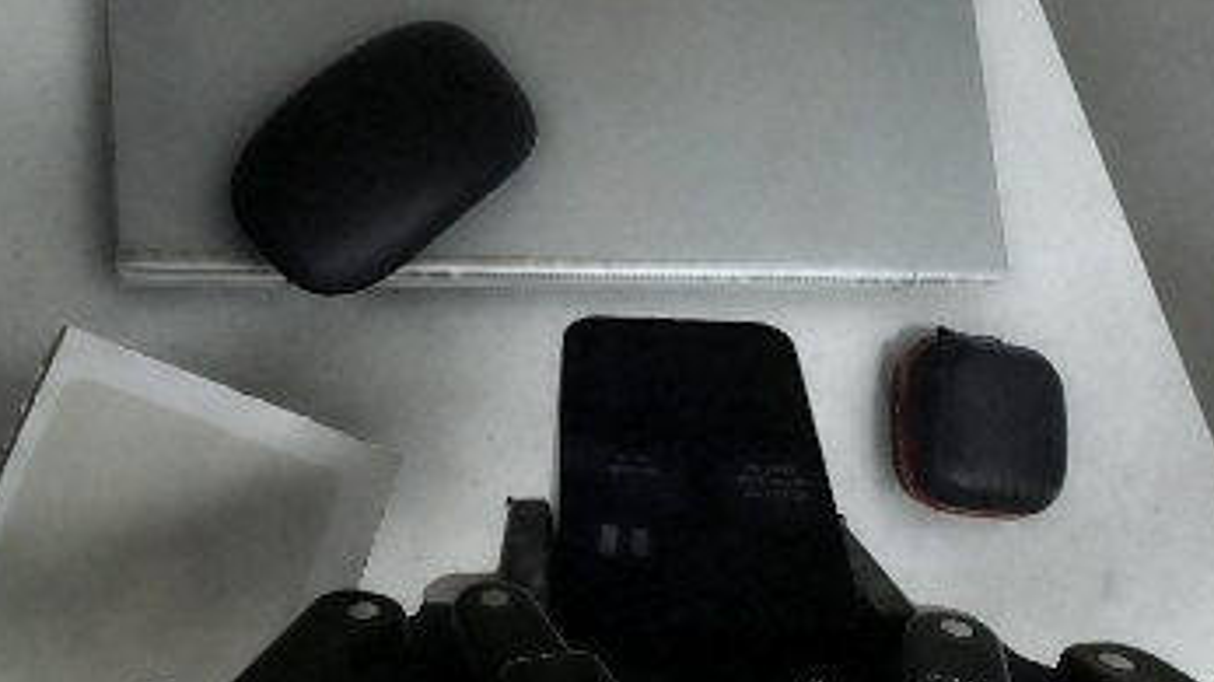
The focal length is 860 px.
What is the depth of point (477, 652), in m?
0.11
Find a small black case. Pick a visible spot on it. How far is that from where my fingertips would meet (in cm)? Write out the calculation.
Where the fingertips would meet: at (671, 551), depth ≈ 17.1 cm
Small black case: at (1009, 403), depth ≈ 34.5 cm
Forward = object depth - fingertip depth = 34.5 - 17.1 = 17.4 cm
Right of the fingertips ≈ 17.6 cm
Down from the fingertips ≈ -4.2 cm
Total distance = √(forward² + right² + down²) = √(17.4² + 17.6² + (-4.2)²) = 25.1 cm
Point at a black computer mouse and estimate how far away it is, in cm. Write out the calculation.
Position in the image: (386, 155)
Edges: (313, 77), (443, 231)
Size in the image = √((443 - 313)² + (231 - 77)²) = 202 px
Physical size ≈ 6.0 cm
Distance = focal length × physical size / size in the image = 860 × 6.0 / 202 = 25.5 cm
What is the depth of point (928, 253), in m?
0.36
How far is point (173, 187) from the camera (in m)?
0.27
